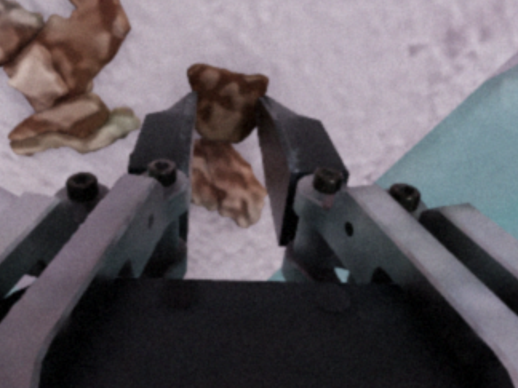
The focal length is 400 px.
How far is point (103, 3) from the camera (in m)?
0.135
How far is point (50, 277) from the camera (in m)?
0.043
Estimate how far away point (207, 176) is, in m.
0.167
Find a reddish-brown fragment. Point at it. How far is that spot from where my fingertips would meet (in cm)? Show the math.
Where the fingertips would meet: pixel (226, 100), depth ≈ 13.9 cm
Reddish-brown fragment: pixel (216, 110), depth ≈ 13.6 cm
Ahead = object depth - fingertip depth = 13.6 - 13.9 = -0.3 cm
Right of the fingertips ≈ -0.3 cm
Down from the fingertips ≈ 0.4 cm
Distance = √(ahead² + right² + down²) = √((-0.3)² + (-0.3)² + 0.4²) = 0.6 cm
